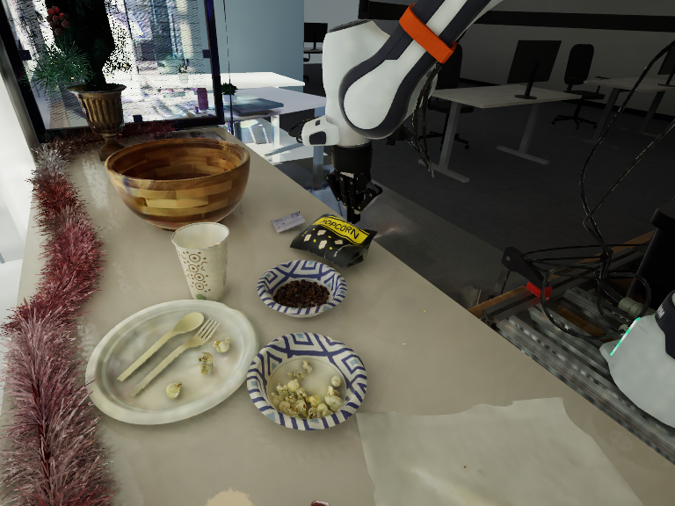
What's the camera's distance to the large wooden bowl near [182, 198]? Round it.
Answer:
71cm
How far back from the lens is the cream fork near [160, 368]? Round it.
Answer:
49cm
Who's closer to the camera, the cream spoon near [181, 327] or the small tree near [81, 34]?
Answer:
The cream spoon
Is the point at [201, 110] in front of the patterned paper cup near [204, 256], as seen from the camera?
Answer:
No
What's the camera depth reading for the point at [364, 230]? Round it.
Answer:
75cm
depth from camera for the point at [571, 332]
Round it.
Answer:
62cm
Is the point at [94, 95] more distant from the camera than 70cm?
Answer:
Yes
is the point at [496, 452] more distant from the lens than the point at [104, 276]
Answer:
No
